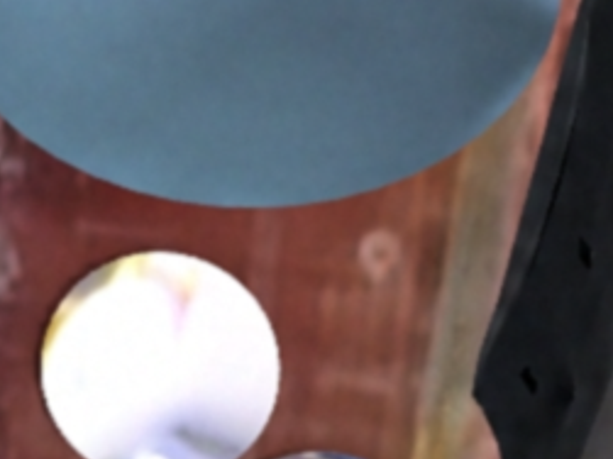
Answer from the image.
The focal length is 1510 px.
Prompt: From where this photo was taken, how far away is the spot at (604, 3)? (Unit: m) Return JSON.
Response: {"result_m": 0.099}

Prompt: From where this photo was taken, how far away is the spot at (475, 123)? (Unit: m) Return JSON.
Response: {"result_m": 0.140}

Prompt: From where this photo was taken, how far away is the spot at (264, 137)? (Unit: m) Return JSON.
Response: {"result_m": 0.141}

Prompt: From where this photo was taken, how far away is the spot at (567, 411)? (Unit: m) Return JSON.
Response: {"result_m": 0.121}

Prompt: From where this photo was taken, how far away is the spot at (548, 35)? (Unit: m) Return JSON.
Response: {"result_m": 0.131}

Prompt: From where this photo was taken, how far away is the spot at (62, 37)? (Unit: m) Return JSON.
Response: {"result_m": 0.130}

